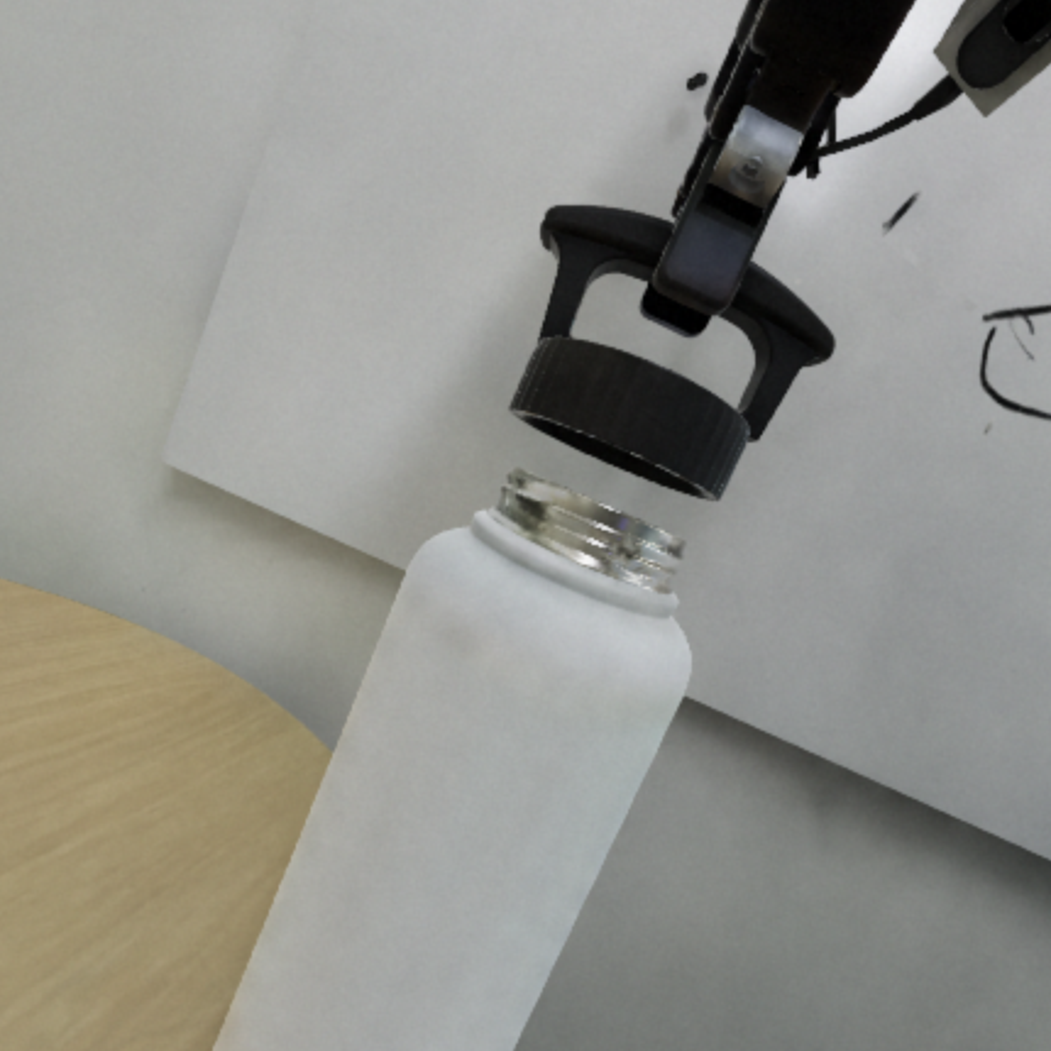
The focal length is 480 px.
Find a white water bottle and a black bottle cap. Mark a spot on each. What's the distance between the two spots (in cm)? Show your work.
White water bottle: at (543, 768), depth ~ 10.8 cm
Black bottle cap: at (612, 428), depth ~ 11.2 cm
Offset in the image plane ~ 8.0 cm
Depth offset = 11.2 - 10.8 = 0.4 cm
Total distance = sqrt(offset in the image plane**2 + depth offset**2) = sqrt(8.0**2 + 0.4**2) = 8.0 cm
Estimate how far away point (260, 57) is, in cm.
36.0
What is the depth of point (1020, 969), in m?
0.36
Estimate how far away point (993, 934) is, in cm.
35.9
